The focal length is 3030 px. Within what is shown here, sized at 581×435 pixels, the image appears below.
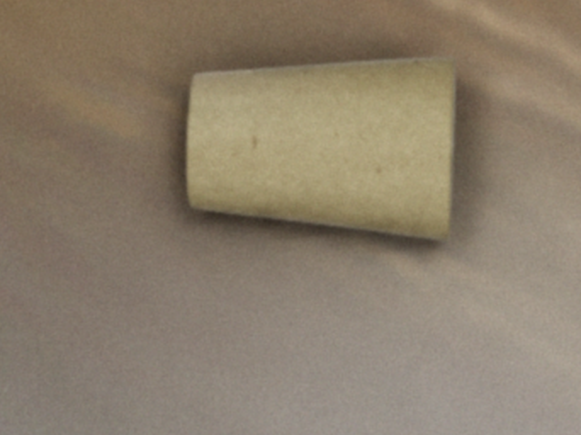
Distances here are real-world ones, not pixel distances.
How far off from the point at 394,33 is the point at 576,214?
31mm

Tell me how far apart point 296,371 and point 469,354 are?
0.021m

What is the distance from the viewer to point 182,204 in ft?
1.188

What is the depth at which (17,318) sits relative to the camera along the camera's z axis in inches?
14.12

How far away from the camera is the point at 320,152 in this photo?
34.5cm

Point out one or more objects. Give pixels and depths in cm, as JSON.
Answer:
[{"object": "tan cork", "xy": [361, 128], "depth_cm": 34.4}]

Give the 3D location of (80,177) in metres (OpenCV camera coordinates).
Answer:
(-0.025, -0.005, 0.362)

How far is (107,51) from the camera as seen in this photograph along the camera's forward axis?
366 millimetres

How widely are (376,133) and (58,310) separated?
0.148 feet

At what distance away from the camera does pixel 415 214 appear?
1.137 ft

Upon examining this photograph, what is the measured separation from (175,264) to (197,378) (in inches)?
0.55

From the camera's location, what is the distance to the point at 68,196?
36.2cm

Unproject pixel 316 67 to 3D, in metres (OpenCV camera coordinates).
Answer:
(0.003, -0.017, 0.351)

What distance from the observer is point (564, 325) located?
361mm

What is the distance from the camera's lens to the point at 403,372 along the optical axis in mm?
359
